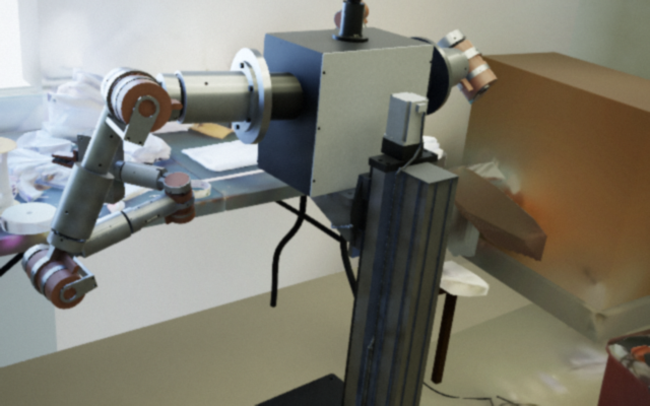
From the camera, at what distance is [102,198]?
1348mm

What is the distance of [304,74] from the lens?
1374mm

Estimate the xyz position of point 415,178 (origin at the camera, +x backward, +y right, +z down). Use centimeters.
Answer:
(-134.5, 16.3, -4.5)

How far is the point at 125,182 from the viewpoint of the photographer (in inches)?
61.73

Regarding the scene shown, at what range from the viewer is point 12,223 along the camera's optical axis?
1.702 meters

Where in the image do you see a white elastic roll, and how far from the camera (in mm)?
(38, 212), 1762 mm

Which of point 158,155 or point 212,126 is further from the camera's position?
point 212,126

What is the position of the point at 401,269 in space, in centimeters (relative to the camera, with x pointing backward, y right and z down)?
(-141.9, 14.5, 12.6)

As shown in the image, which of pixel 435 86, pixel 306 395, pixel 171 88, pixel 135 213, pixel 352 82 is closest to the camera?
pixel 171 88

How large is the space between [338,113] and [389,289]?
36.0 centimetres

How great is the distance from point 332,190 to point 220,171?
789mm

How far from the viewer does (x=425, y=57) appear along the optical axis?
149.0cm

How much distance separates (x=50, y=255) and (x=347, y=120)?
59.7cm

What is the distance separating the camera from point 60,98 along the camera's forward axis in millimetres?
2243

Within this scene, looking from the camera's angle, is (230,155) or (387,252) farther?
(230,155)

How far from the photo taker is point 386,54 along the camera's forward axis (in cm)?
141.9

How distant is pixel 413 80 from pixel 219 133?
1120 mm

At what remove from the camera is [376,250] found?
142.4 centimetres
